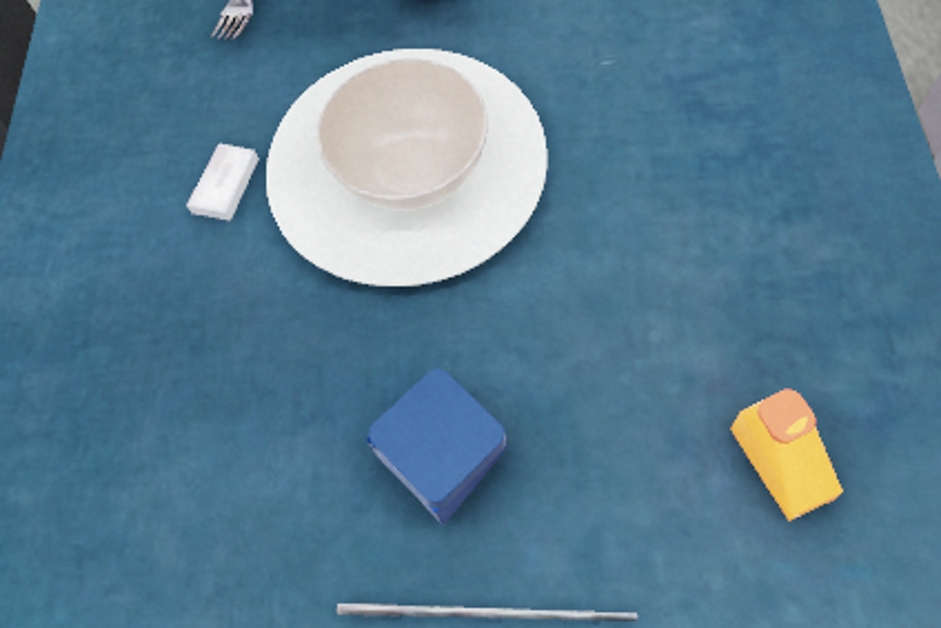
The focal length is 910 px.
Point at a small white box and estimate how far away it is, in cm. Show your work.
Position in the image: (214, 187)
Edges: (207, 214), (240, 148)
Size in the image = √((240 - 207)² + (214 - 148)²) = 74 px
Real size ≈ 5.8 cm
Distance from the camera = focal length · real size / size in the image = 910 · 5.8 / 74 = 71.3 cm
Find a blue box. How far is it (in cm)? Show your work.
Position in the image: (462, 438)
Edges: (397, 400), (479, 482)
Size in the image = √((479 - 397)² + (482 - 400)²) = 116 px
Real size ≈ 7.3 cm
Distance from the camera = focal length · real size / size in the image = 910 · 7.3 / 116 = 57.3 cm
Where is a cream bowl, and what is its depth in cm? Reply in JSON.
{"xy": [409, 112], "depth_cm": 68.3}
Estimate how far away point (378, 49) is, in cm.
74.3
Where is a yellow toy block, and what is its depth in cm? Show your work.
Position in the image: (764, 433)
Edges: (760, 402), (822, 505)
Size in the image = √((822 - 760)² + (505 - 402)²) = 120 px
Real size ≈ 7.2 cm
Distance from the camera = focal length · real size / size in the image = 910 · 7.2 / 120 = 54.6 cm
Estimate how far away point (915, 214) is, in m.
0.634
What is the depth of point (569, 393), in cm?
59.0
